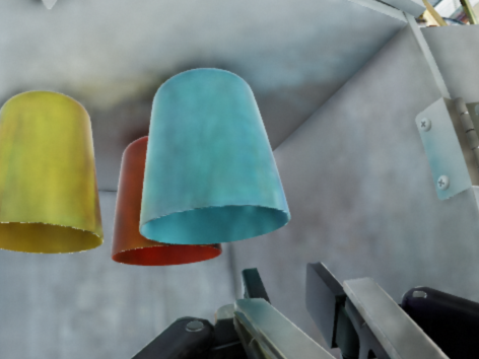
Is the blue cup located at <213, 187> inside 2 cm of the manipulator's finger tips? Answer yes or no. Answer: No
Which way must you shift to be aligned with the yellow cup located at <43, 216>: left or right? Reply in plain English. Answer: In the photo, the yellow cup located at <43, 216> is found to the left of the gripper.
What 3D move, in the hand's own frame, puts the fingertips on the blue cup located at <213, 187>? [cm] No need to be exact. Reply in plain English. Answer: The TCP reaches the blue cup located at <213, 187> after a tool-frame translation of 3 cm to the left, 4 cm up and 1 cm forward.
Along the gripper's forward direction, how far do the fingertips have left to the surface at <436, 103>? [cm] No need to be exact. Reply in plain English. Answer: To be level with the surface at <436, 103>, the gripper must still advance 1 cm.
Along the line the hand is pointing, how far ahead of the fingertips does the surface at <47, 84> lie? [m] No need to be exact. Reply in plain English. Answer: The along-axis distance from the fingertips to the surface at <47, 84> works out to 0.06 m.
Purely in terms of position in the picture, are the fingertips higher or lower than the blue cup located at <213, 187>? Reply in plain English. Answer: In the picture, the fingertips appear lower than the blue cup located at <213, 187>.
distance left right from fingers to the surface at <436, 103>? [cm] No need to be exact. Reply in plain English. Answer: Compared with the fingertips, the surface at <436, 103> sits off to the side by 8 cm to the right.
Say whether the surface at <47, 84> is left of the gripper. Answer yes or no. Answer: Yes
